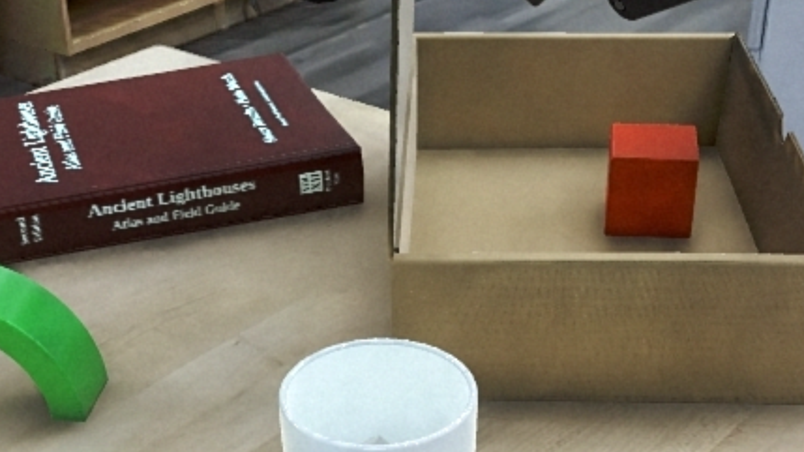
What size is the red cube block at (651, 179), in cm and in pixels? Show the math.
Physical span ≈ 7.1 cm
Edge pixels: (649, 237), (654, 123)
Apparent span = √((654 − 649)² + (237 − 123)²) = 114 px
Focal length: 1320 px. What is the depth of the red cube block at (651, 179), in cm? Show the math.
Distance from the camera = focal length × physical span ÷ apparent span = 1320 × 7.1 ÷ 114 = 82.2 cm
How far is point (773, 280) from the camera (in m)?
0.617
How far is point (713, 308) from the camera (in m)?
0.629
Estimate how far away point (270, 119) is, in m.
0.902
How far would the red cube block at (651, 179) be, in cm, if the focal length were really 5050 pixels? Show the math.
Distance from the camera = focal length × physical span ÷ apparent span = 5050 × 7.1 ÷ 114 = 314.5 cm
